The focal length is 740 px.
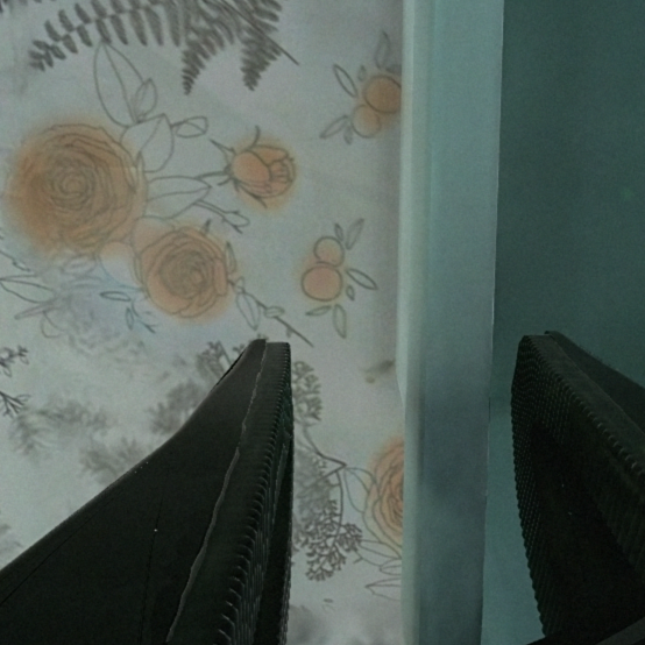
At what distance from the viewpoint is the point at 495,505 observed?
0.175 metres

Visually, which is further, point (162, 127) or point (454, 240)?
point (162, 127)

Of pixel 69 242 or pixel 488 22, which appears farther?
pixel 69 242

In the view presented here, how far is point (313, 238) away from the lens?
0.231 m

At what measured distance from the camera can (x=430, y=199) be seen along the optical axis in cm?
8.6

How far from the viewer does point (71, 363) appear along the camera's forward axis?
0.756 feet

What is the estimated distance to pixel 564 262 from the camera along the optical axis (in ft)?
0.773

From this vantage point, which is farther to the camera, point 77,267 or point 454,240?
point 77,267

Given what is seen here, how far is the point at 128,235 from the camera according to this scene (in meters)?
0.227

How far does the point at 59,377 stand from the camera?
9.08 inches

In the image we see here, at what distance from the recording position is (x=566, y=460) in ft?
0.327

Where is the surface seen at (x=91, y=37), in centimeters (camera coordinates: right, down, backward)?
(-6.9, -8.5, -22.0)

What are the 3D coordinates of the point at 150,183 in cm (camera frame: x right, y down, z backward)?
(-5.3, -4.3, -22.6)

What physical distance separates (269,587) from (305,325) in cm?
14.7

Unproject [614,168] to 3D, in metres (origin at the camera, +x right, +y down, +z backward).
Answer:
(0.093, -0.049, -0.234)

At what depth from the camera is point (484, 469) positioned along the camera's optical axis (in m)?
0.090

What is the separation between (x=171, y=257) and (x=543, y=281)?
0.387 feet

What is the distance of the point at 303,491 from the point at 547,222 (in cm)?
11.7

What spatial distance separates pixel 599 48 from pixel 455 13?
0.170 m

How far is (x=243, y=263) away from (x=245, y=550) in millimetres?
181

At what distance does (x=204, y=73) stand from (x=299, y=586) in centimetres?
16.6
